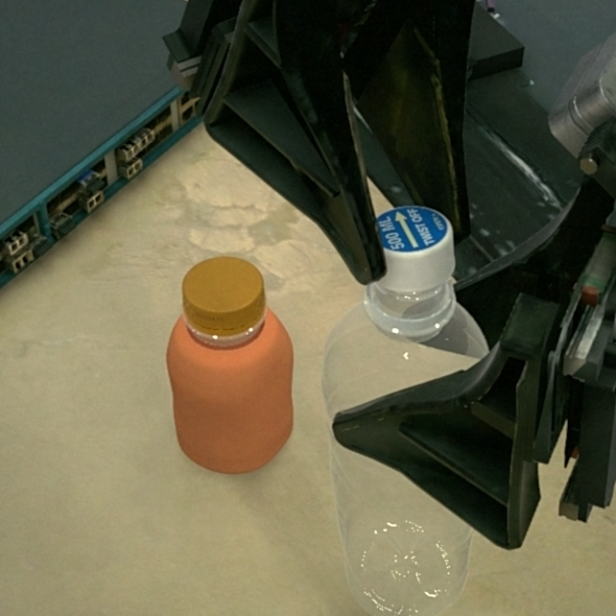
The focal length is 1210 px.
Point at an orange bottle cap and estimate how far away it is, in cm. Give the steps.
Position in the image: (214, 287)
Edges: (182, 293), (264, 293)
Size in pixels = 264 − 182 = 82 px
Actual size ≈ 3.9 cm
Distance from the camera = focal length × actual size ÷ size in pixels = 1210 × 3.9 ÷ 82 = 57.5 cm
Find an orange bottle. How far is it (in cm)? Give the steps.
Position in the image: (235, 411)
Edges: (172, 393), (292, 382)
Size in pixels = √((292 − 172)² + (393 − 382)²) = 121 px
Actual size ≈ 6.1 cm
Distance from the camera = focal length × actual size ÷ size in pixels = 1210 × 6.1 ÷ 121 = 61.0 cm
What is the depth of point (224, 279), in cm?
58.4
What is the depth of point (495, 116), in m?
0.88
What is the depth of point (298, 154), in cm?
38.6
